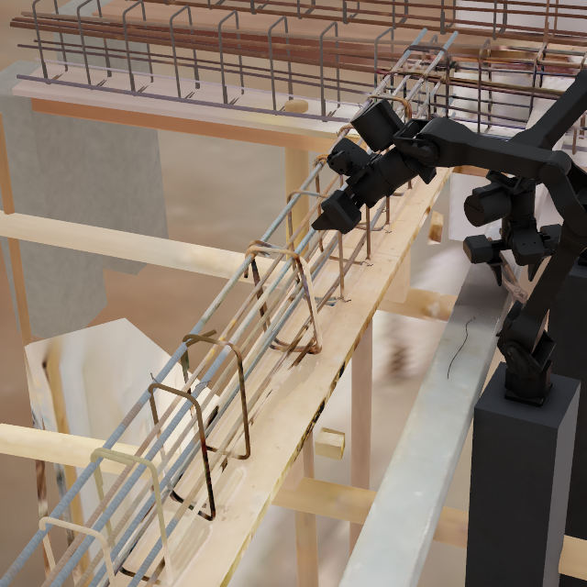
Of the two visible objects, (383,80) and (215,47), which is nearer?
(383,80)

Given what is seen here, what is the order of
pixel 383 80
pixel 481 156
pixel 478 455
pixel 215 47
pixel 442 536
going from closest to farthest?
pixel 481 156 → pixel 478 455 → pixel 442 536 → pixel 383 80 → pixel 215 47

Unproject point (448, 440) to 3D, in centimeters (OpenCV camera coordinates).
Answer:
(24.4, 23.2, 192.8)

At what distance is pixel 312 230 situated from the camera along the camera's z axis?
226.1 cm

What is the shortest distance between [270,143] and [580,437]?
4.059 feet

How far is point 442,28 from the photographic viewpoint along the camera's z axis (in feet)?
11.374

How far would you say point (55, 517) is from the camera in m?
1.658

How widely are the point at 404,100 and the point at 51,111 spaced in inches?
49.08

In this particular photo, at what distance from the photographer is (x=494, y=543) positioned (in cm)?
213.1

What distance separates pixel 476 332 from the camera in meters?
2.177

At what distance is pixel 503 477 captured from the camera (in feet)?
6.709

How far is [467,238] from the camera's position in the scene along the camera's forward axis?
87.12 inches

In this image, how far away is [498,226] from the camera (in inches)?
98.12

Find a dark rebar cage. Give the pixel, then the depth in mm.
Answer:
[121, 28], 3356 mm

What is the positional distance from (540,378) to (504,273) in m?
0.403

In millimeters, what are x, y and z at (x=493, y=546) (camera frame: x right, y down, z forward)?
(350, 442, 2135)

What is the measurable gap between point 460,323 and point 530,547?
0.410m

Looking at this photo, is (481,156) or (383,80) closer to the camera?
(481,156)
